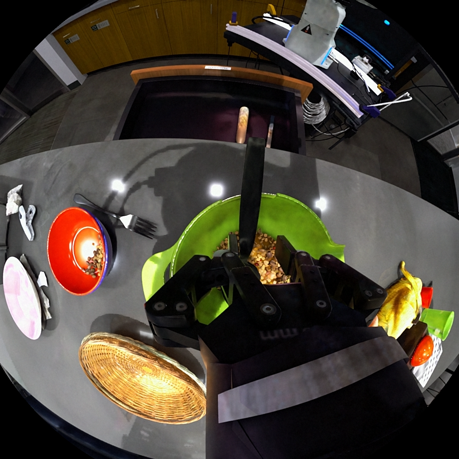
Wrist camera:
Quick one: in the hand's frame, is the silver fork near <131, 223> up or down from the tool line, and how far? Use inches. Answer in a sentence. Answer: The gripper's vertical error to the silver fork near <131, 223>, expressed in its own frame, is 0.5 inches down.
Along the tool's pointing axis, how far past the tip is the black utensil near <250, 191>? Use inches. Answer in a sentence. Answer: Counting only the direction the gripper points, the black utensil near <250, 191> is ahead of the jaw tips by 1.2 inches.
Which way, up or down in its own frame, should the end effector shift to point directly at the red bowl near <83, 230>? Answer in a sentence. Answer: For pointing at the red bowl near <83, 230>, the required vertical shift in the gripper's own frame is down.
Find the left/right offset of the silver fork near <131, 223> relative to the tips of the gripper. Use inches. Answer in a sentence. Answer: To be in line with the silver fork near <131, 223>, the fingertips should slide 7.1 inches left.
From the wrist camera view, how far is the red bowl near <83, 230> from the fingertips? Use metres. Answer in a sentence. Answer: The separation between the fingertips and the red bowl near <83, 230> measures 0.294 metres.
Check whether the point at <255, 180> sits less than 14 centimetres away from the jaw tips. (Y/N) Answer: Y
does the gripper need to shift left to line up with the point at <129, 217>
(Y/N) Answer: Y
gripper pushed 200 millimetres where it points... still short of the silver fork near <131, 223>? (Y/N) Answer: N
